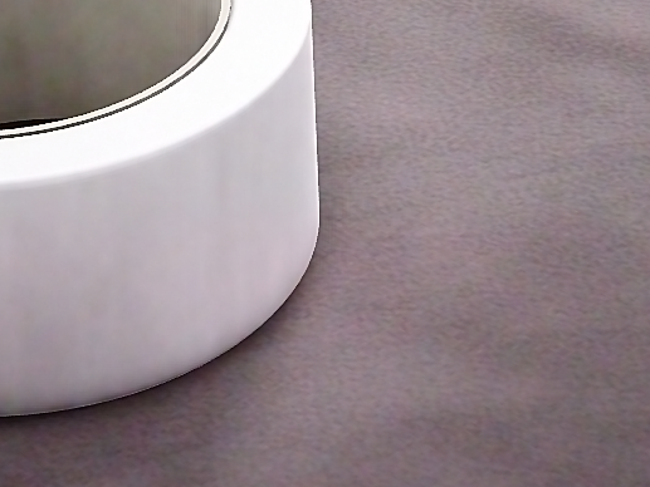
Q: How far does the camera sit from the surface at (57, 407)?
Options: 36.7 cm | 17.1 cm
A: 36.7 cm
Q: Can you measure the white roll located at (179, 3) to the surface at (92, 185)?
Options: 2.6 cm | 7.7 cm | 4.4 cm | 1.5 cm
A: 7.7 cm
Q: Along the viewing direction, how far away is the white roll located at (179, 3)?
Options: 10.0 cm | 20.3 cm | 41.2 cm | 4.9 cm
A: 41.2 cm
Q: Quick one: depth of the surface at (123, 206)?
Options: 20.2 cm | 34.9 cm
A: 34.9 cm
Q: Determine the distance from the surface at (325, 195) to the surface at (449, 298).
Options: 3.9 cm | 6.6 cm
A: 3.9 cm
Q: depth from camera for the surface at (60, 126)
Options: 17.1 cm | 4.0 cm | 8.2 cm | 35.3 cm
A: 35.3 cm
